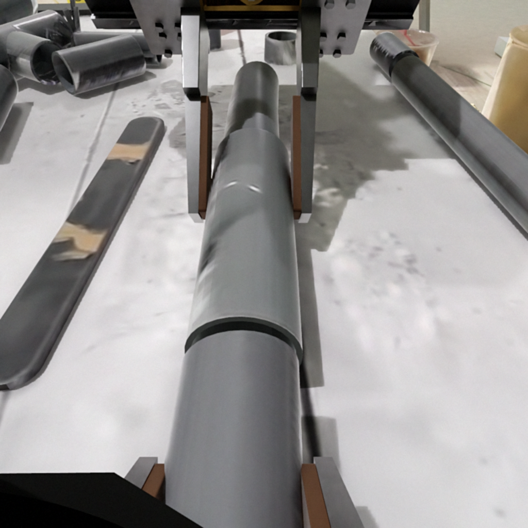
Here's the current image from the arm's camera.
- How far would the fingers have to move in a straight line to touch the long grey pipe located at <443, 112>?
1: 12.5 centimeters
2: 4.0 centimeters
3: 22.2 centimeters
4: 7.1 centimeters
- 3
